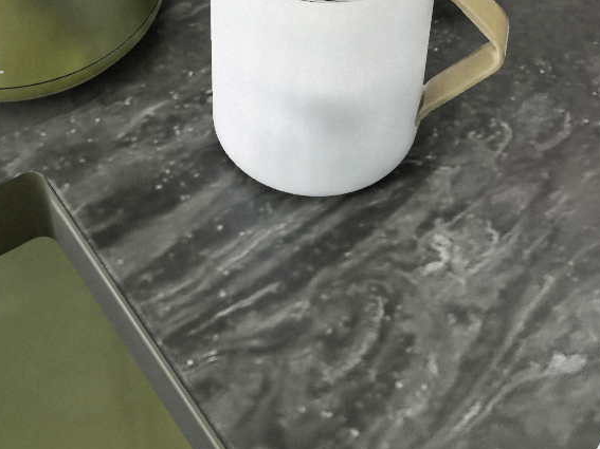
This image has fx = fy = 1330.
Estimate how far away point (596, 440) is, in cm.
51.4
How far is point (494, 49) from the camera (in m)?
0.559
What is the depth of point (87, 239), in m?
0.576
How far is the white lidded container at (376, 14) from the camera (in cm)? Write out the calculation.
True span ≈ 12.0 cm
Edges: (210, 18), (503, 11)
Apparent span = √((503 − 210)² + (18 − 11)²) = 293 px
Depth = focal length × true span ÷ apparent span = 1330 × 12.0 ÷ 293 = 54.5 cm
